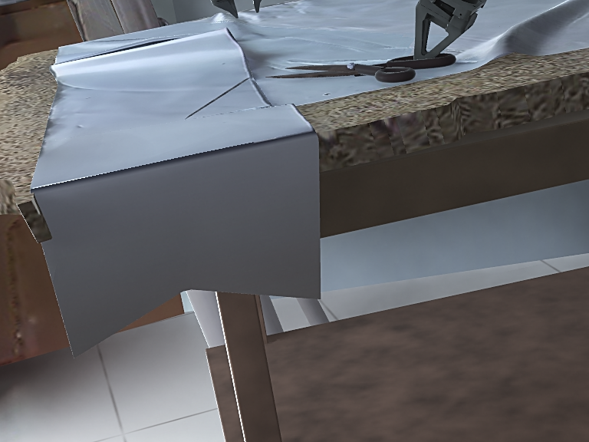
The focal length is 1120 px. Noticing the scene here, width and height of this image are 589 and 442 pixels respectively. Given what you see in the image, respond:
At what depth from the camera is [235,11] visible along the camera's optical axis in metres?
1.425

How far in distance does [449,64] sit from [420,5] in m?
0.081

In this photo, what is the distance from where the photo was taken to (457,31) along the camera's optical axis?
1362mm

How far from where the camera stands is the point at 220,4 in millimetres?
1377

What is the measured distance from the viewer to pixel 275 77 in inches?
57.71

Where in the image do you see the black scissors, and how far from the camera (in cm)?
[399,69], 135.4 cm

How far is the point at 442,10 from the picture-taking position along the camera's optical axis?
136.6 centimetres

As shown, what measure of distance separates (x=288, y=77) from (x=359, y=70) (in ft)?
0.336

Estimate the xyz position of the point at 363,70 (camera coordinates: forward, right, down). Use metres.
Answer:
(1.397, 0.086, -0.188)

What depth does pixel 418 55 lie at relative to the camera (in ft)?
4.615

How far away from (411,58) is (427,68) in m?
0.040

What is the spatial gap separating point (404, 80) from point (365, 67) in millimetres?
82

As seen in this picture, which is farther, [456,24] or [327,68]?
[327,68]

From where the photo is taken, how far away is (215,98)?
1.397 meters

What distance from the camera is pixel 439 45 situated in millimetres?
1387

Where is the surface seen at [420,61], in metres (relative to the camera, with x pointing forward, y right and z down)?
(1.384, 0.156, -0.197)

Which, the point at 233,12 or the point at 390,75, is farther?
the point at 233,12
